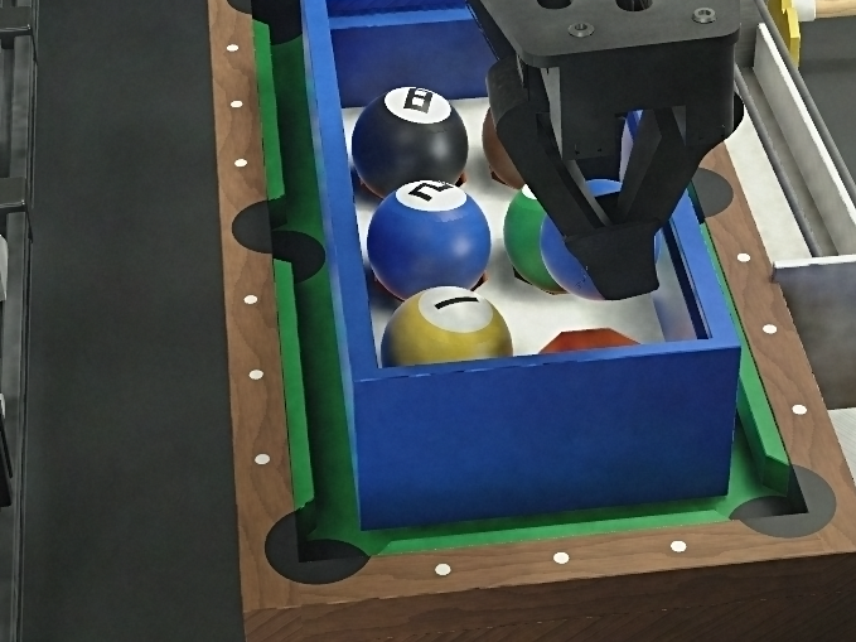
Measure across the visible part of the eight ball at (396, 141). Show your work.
Actual size: about 3.3 cm
Opposite edges: (351, 151), (466, 128)
Size in the image = sqrt((466 - 351)^2 + (151 - 128)^2) = 117 px
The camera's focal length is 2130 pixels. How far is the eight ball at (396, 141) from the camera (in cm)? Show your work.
Depth = focal length * actual size / size in the image = 2130 * 3.3 / 117 = 60.1 cm
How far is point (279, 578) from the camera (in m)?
0.495
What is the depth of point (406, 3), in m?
0.634
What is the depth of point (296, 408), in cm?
54.3
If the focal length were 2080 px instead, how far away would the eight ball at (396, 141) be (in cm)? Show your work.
Depth = focal length * actual size / size in the image = 2080 * 3.3 / 117 = 58.7 cm
